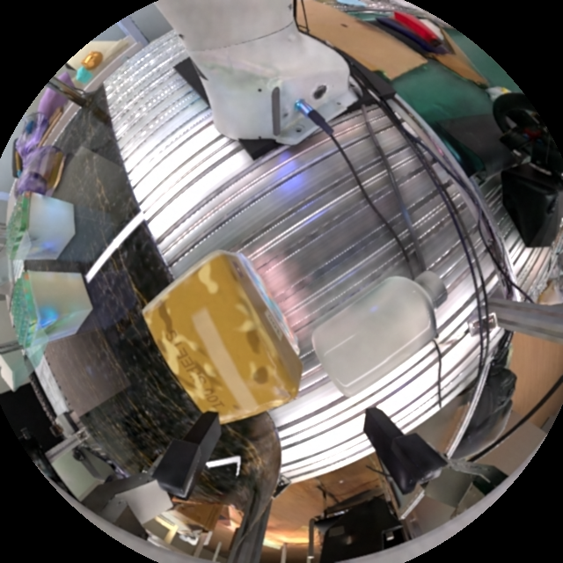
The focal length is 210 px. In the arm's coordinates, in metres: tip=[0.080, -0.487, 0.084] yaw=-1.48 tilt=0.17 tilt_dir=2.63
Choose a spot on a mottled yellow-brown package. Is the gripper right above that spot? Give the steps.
Mottled yellow-brown package: pixel (200, 317)
Where the gripper would land: (296, 392)
Offset right in the image ~ -0.064 m
Offset up in the image ~ 0.057 m
Image right, in the arm's axes = (cos(yaw), sin(yaw)) = (cos(-1.48), sin(-1.48)) = (0.091, -0.996)
Image up, in the arm's axes = (-sin(yaw), cos(yaw)) = (0.996, 0.091)
Move = offset right * image right + offset up * image up = -0.064 * (0.091, -0.996) + 0.057 * (0.996, 0.091) = (0.051, 0.069) m
Goal = tip + move = (0.080, -0.487) + (0.051, 0.069) = (0.131, -0.418) m
Length of the move = sqrt(0.051**2 + 0.069**2) = 0.086 m
Lined up (within 0.02 m)? 0.086 >= 0.02, so no
